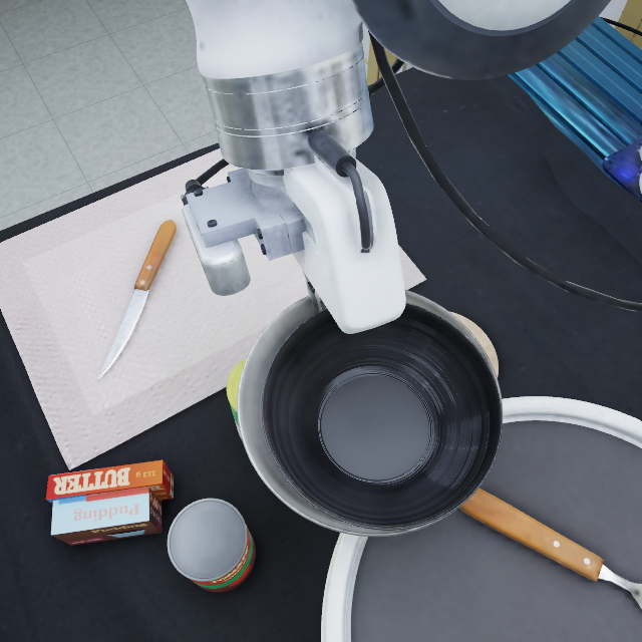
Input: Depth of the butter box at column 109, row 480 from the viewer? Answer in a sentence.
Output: The camera is 542 mm from the butter box at column 109, row 480.
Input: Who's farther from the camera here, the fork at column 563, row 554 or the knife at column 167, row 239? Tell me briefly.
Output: The knife, by depth.
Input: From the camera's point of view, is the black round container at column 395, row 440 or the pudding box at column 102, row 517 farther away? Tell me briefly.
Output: The pudding box.
